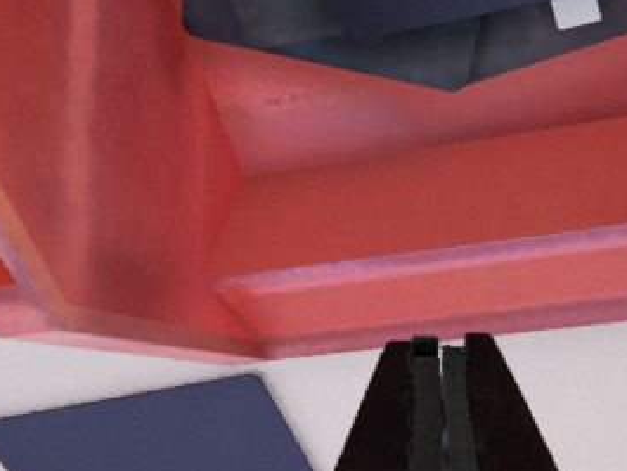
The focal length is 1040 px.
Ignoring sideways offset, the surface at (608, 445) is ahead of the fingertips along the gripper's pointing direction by 3 inches.
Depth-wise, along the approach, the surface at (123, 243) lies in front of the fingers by 2 inches.
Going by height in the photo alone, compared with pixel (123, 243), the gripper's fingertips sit lower.
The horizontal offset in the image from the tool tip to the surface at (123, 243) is 2 inches to the left.
